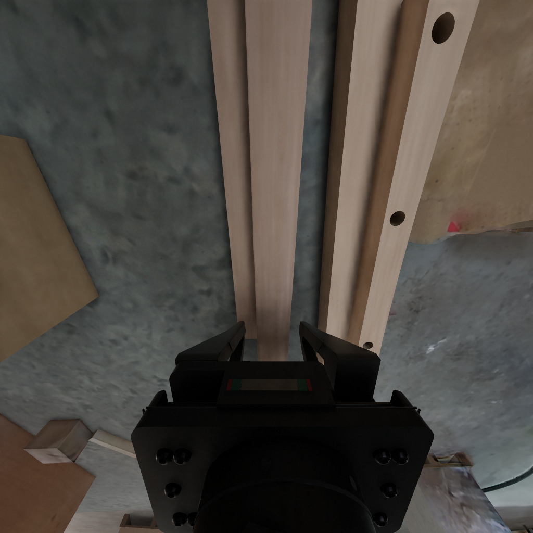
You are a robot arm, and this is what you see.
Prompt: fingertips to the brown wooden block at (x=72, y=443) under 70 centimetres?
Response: yes

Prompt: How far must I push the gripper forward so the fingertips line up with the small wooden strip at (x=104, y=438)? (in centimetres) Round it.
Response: I'd say 7 centimetres.

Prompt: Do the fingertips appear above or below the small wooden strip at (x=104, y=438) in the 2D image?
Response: The fingertips appear above the small wooden strip at (x=104, y=438) in the 2D image.

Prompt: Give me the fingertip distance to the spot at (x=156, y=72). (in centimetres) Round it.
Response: I estimate 21 centimetres.

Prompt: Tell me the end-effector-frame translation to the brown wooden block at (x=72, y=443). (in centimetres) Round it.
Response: You'd move 32 centimetres left, 25 centimetres down and 5 centimetres forward.

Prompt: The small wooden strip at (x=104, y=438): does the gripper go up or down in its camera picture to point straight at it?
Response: I'd say down.

